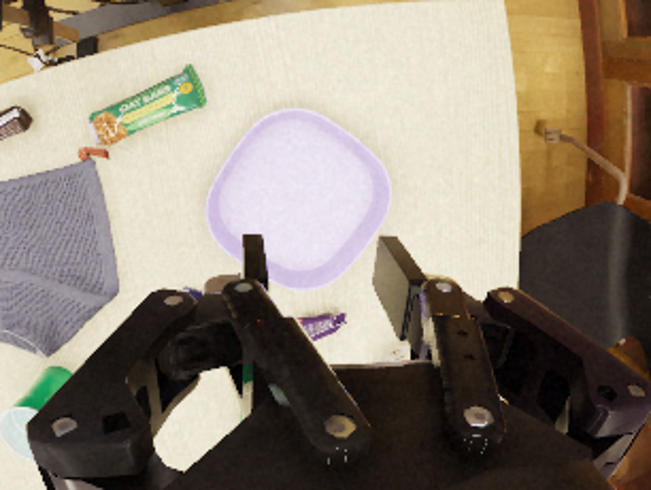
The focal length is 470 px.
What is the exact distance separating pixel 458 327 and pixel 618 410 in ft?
0.139

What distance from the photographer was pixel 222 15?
106.1 centimetres

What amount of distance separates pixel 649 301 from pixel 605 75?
2.076ft

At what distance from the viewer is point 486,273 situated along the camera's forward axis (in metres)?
0.611

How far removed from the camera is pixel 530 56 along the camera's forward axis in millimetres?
1239

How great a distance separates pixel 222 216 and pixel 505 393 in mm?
430

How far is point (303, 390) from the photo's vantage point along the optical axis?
3.17 inches

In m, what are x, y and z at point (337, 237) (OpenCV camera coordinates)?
(0.014, -0.009, 0.549)

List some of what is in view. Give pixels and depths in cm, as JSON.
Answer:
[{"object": "purple container", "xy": [324, 175], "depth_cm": 52.1}, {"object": "dark gray towel", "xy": [28, 229], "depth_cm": 47.2}, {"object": "green snack package", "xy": [126, 118], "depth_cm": 43.7}]

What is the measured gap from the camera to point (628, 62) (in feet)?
3.414

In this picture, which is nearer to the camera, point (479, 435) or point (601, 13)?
point (479, 435)

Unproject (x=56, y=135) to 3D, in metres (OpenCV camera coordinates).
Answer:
(-0.292, -0.125, 0.449)

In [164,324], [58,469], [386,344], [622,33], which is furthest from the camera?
[622,33]

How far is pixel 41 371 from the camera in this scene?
1.735 ft

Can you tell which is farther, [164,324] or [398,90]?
[398,90]

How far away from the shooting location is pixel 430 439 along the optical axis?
80 mm

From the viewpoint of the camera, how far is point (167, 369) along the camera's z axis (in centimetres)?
11.5

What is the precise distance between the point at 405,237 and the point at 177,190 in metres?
0.274
